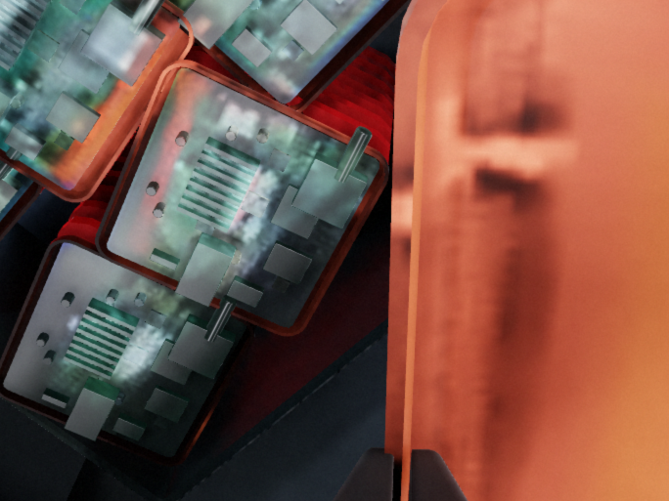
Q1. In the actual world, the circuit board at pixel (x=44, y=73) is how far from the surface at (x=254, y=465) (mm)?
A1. Approx. 775 millimeters.

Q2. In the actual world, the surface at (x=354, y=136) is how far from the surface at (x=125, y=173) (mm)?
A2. Approx. 126 millimeters.

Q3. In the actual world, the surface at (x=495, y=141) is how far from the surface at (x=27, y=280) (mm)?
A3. Approx. 668 millimeters.

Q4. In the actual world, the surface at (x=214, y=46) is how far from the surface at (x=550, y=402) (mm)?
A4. Approx. 430 millimeters.

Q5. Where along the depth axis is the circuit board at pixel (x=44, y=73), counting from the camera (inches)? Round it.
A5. Approx. 21 inches.

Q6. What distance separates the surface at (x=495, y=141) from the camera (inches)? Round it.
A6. Approx. 4 inches.

